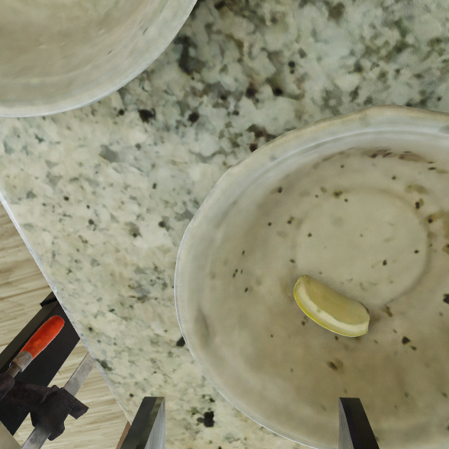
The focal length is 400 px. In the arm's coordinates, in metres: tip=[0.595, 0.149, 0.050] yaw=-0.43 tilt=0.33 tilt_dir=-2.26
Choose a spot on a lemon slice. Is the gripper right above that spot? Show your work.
Lemon slice: pixel (317, 299)
Where the gripper would land: (271, 249)
Error right in the picture ≈ 0.030 m
Error up in the picture ≈ -0.028 m
Picture right, in the arm's axes = (cos(yaw), sin(yaw)) = (cos(-0.43), sin(-0.43)) = (0.909, -0.417)
Picture up, in the arm's axes = (-sin(yaw), cos(yaw)) = (0.417, 0.909)
Move = error right × picture right + error up × picture up = 0.030 × (0.909, -0.417) + (-0.028) × (0.417, 0.909) = (0.016, -0.038) m
Target = tip + move = (0.595, 0.149) + (0.016, -0.038) = (0.611, 0.111) m
Distance to move = √(0.016² + (-0.038)²) = 0.041 m
Lined up (within 0.02 m)? 0.041 ≥ 0.02, so no
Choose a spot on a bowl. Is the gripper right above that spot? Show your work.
Bowl: pixel (444, 202)
Where the gripper would land: (271, 249)
Error right in the picture ≈ 0.102 m
Error up in the picture ≈ 0.037 m
Picture right, in the arm's axes = (cos(yaw), sin(yaw)) = (cos(-0.43), sin(-0.43)) = (0.909, -0.417)
Picture up, in the arm's axes = (-sin(yaw), cos(yaw)) = (0.417, 0.909)
Move = error right × picture right + error up × picture up = 0.102 × (0.909, -0.417) + 0.037 × (0.417, 0.909) = (0.108, -0.009) m
Target = tip + move = (0.595, 0.149) + (0.108, -0.009) = (0.703, 0.140) m
Distance to move = √(0.108² + (-0.009)²) = 0.108 m
Lined up (within 0.02 m)? 0.108 ≥ 0.02, so no
